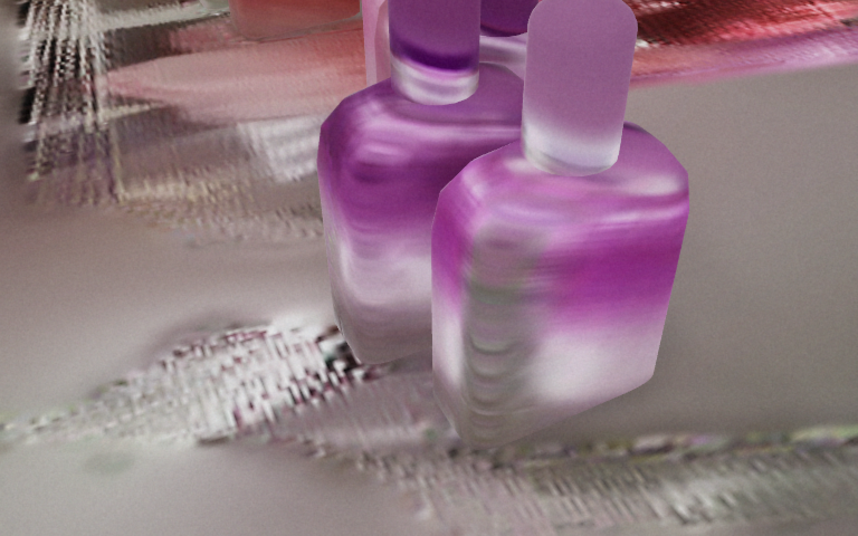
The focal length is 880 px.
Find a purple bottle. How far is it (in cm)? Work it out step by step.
Position in the image: (514, 309)
Edge pixels: (432, 225), (685, 225)
Apparent span = 685 − 432 = 253 px
Real span ≈ 6.0 cm
Distance = focal length × real span / apparent span = 880 × 6.0 / 253 = 20.9 cm
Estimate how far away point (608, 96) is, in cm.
17.6
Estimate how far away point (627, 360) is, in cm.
23.1
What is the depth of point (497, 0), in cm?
23.1
